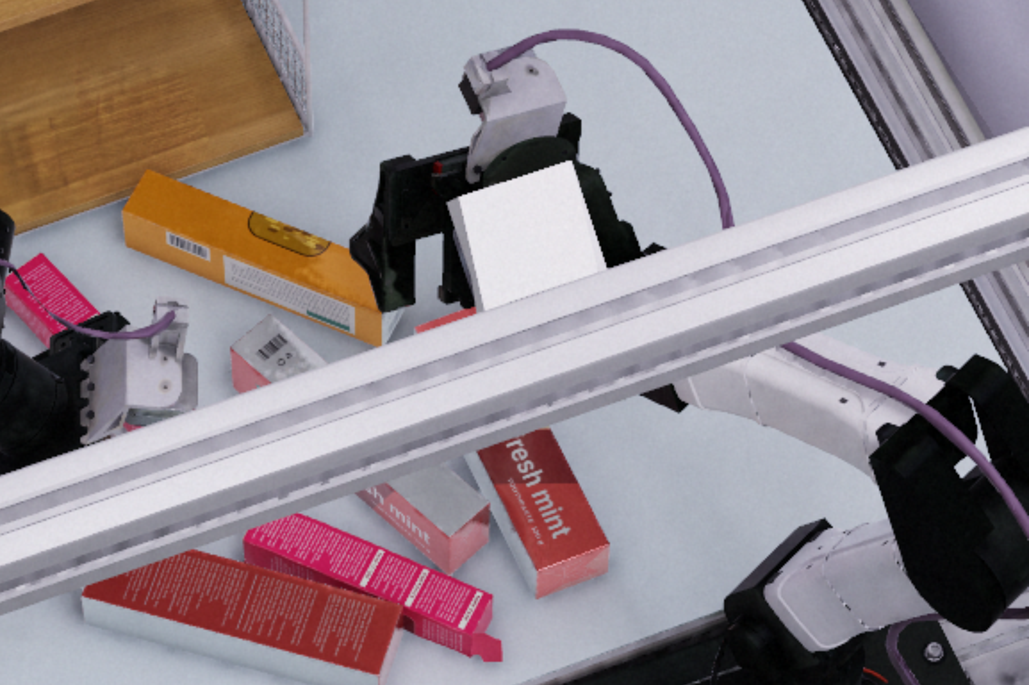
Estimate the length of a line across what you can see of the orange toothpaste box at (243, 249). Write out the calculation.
Physical span ≈ 19.8 cm
Edges: (126, 203), (402, 313)
Span in the image = √((402 − 126)² + (313 − 203)²) = 297 px
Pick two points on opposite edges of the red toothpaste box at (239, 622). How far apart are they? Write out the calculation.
Physical span ≈ 6.5 cm
Edges: (229, 663), (255, 565)
Span in the image = √((255 − 229)² + (663 − 565)²) = 101 px
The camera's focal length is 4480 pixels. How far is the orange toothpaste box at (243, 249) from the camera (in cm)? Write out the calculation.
Distance from the camera = focal length × physical span / span in the image = 4480 × 19.8 / 297 = 298.7 cm
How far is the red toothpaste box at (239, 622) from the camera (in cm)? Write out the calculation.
Distance from the camera = focal length × physical span / span in the image = 4480 × 6.5 / 101 = 288.3 cm
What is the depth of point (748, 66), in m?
3.083
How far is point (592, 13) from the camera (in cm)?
310.4
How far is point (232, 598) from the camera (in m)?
2.832
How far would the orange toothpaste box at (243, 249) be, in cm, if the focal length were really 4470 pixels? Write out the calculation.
Distance from the camera = focal length × physical span / span in the image = 4470 × 19.8 / 297 = 298.0 cm
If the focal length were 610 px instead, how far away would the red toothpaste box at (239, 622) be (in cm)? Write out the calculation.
Distance from the camera = focal length × physical span / span in the image = 610 × 6.5 / 101 = 39.3 cm
